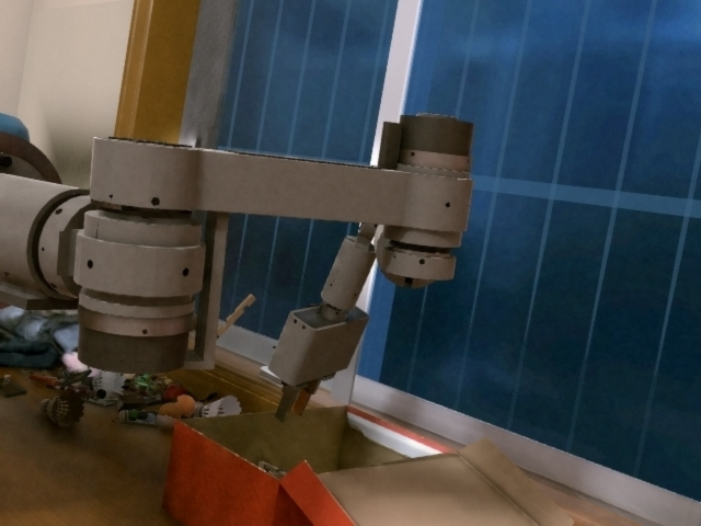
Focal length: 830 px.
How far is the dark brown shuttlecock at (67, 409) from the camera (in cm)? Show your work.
Actual size: about 5.8 cm
Edge pixels: (48, 416), (84, 403)
Apparent size = sqrt((84 - 48)^2 + (416 - 403)^2) = 38 px
Depth = focal length * actual size / apparent size = 830 * 5.8 / 38 = 126.7 cm
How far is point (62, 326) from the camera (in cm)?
170.3
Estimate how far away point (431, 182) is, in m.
0.694
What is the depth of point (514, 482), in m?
1.071
